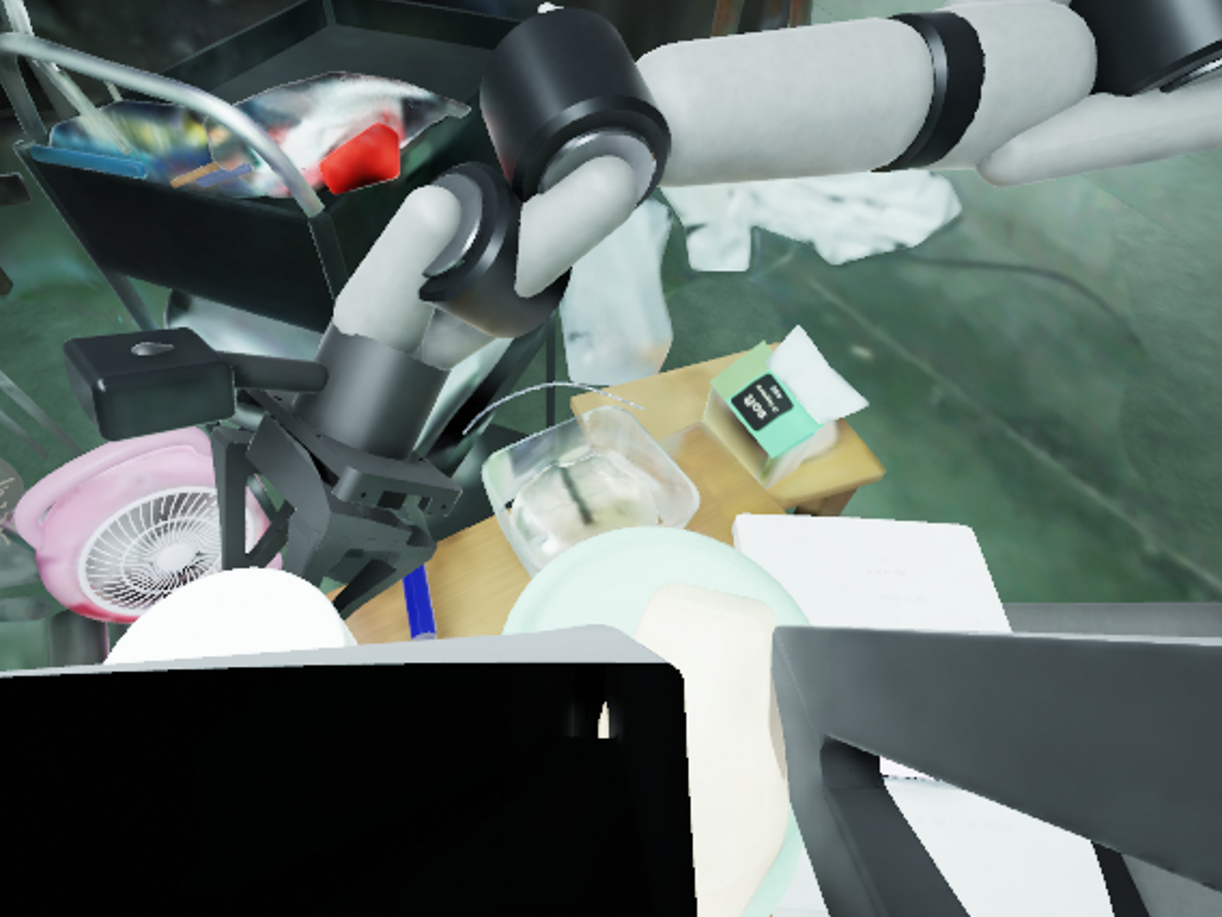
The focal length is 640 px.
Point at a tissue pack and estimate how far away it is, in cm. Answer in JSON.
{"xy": [764, 384], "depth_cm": 66.0}
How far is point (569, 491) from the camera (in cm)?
40.2
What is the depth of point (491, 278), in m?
0.24
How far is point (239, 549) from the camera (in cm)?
31.5
